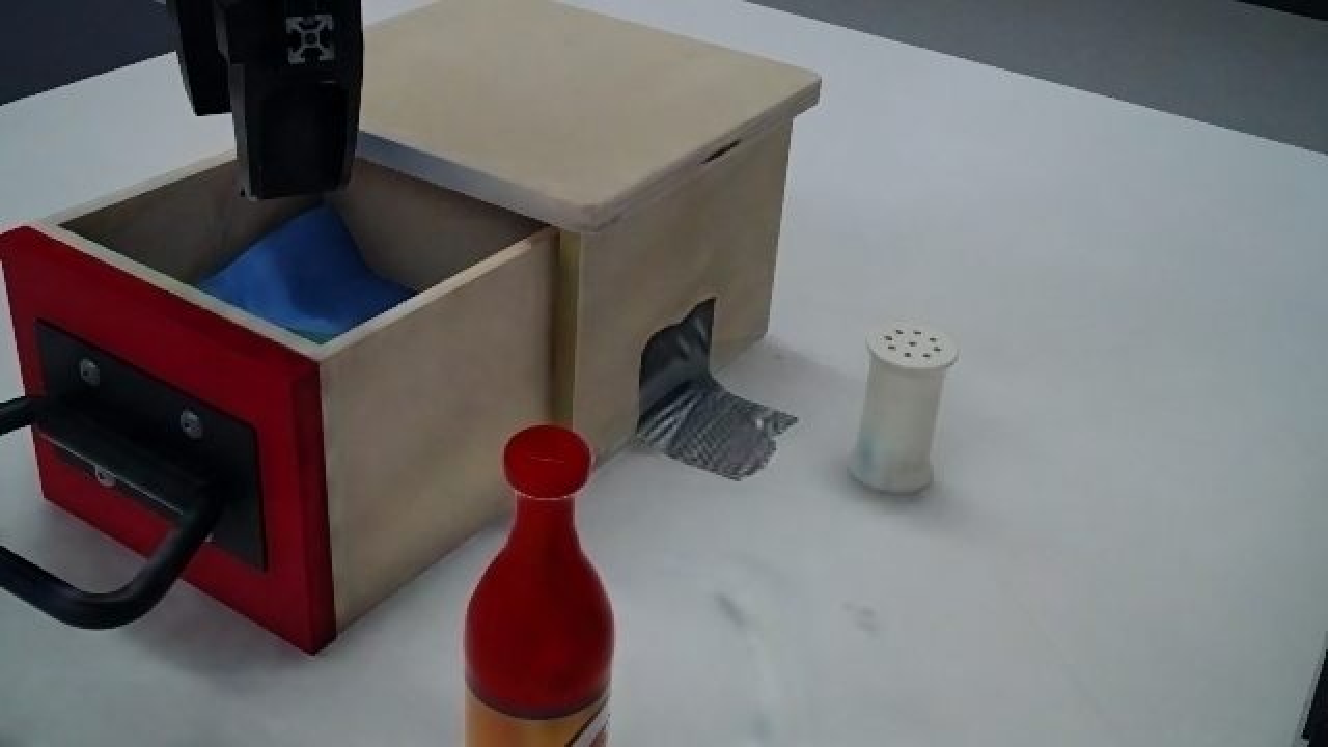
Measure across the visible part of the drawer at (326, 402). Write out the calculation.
Real size ≈ 15.3 cm
Edge pixels: (25, 392), (553, 411)
Size in pixels = √((553 - 25)² + (411 - 392)²) = 528 px
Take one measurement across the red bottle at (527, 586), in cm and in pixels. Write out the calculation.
Real size ≈ 2.7 cm
Edge pixels: (477, 586), (603, 586)
Size in pixels = 603 - 477 = 126 px
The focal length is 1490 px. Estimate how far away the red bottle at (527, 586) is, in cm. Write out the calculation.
Depth = focal length · real size / size in pixels = 1490 · 2.7 / 126 = 31.9 cm
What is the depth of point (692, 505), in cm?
47.7
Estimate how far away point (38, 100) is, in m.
0.724
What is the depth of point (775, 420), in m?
0.524
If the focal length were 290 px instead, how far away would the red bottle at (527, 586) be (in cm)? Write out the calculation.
Depth = focal length · real size / size in pixels = 290 · 2.7 / 126 = 6.2 cm
